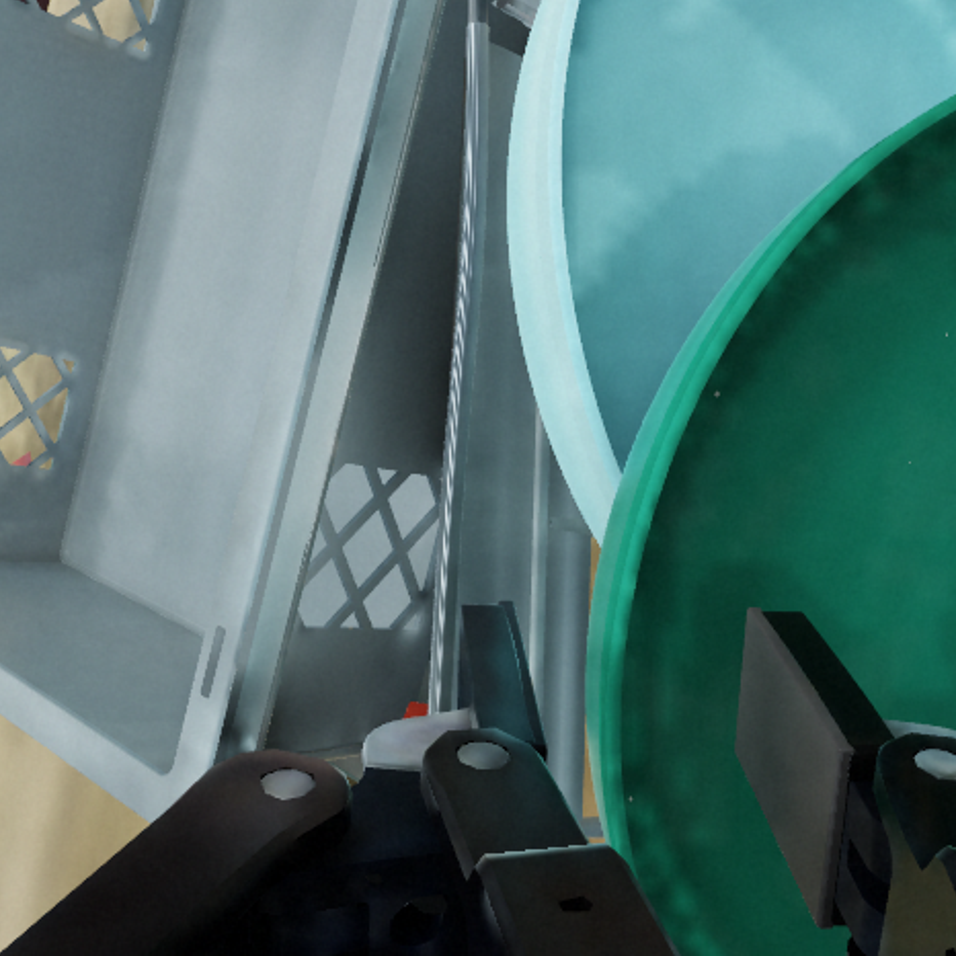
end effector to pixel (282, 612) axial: 20.9 cm.
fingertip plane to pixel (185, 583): 38.9 cm.
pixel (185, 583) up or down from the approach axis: Down.
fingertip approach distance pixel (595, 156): 7.5 cm.
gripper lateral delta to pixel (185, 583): 12.3 cm to the left.
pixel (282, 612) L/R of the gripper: Left.
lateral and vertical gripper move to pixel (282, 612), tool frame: 6.3 cm to the left; 8.3 cm down.
